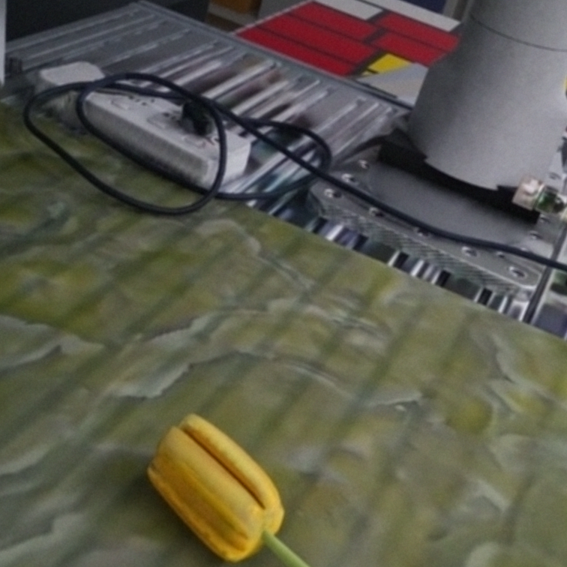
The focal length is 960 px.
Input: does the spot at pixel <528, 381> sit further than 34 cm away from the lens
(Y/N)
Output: Y
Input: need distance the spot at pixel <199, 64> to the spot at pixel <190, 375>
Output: 59.0 cm
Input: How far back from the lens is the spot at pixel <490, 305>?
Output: 81.3 cm
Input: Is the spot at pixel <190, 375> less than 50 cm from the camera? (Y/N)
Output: N
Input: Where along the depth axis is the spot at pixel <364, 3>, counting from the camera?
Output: 193.9 cm
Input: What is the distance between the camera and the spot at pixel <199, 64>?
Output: 112.8 cm
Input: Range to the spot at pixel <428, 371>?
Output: 70.5 cm
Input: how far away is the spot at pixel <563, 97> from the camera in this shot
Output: 92.4 cm
